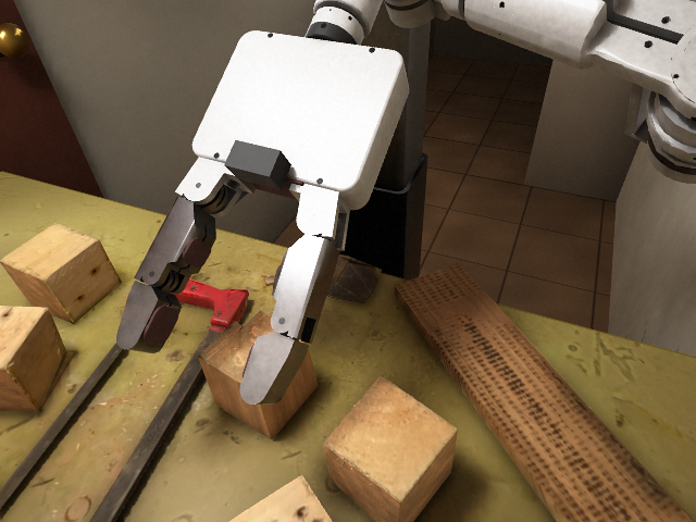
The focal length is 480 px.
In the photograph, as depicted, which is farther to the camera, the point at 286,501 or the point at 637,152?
the point at 637,152

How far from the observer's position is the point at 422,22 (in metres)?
0.54

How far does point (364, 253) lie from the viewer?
909 mm

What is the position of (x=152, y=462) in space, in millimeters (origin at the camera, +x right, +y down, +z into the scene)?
(-183, 190, 452)

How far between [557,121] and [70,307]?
191.9cm

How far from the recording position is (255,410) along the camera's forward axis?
0.44 metres

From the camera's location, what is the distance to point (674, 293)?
39.64 inches

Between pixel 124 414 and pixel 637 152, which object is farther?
pixel 637 152

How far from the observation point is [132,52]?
1.12 metres

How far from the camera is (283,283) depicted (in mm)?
351

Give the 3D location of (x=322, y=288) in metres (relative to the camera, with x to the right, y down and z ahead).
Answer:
(-0.019, 0.021, 0.364)

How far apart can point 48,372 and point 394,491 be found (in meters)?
0.40

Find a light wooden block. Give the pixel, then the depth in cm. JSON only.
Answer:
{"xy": [413, 459], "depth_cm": 36.3}

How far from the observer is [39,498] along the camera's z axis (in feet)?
1.41

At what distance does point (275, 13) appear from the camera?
1.59 meters

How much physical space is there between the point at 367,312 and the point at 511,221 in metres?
1.57

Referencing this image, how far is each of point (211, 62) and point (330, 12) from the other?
109.4 cm

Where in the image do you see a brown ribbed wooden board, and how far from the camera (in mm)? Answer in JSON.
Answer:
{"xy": [564, 445], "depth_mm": 431}

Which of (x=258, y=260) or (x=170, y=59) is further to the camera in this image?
(x=170, y=59)

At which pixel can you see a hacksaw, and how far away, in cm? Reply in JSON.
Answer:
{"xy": [231, 308], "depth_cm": 56.1}
